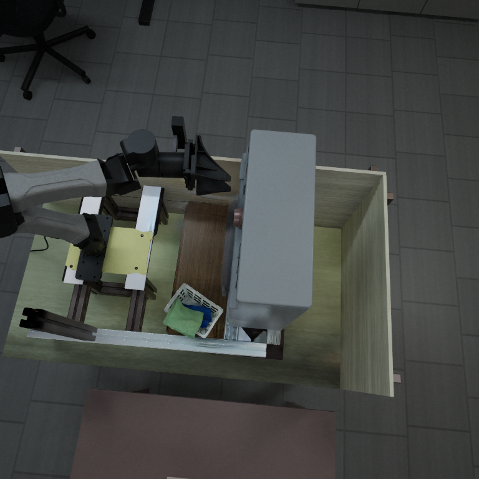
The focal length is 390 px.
1. Can you tell whether the green hand towel seen at <186, 319> is broader than 0.056 metres? Return a boolean.
true
2. Do you think the washing machine seen at <288, 230> or the white basket seen at <188, 300> is closer to the camera?
the washing machine
3. Please give distance of the washing machine seen at <288, 230> from the white basket seen at <188, 300>. (in m)
0.538 metres
4. Let me know the depth of the green hand towel seen at <186, 319>. (in m)
1.132 metres
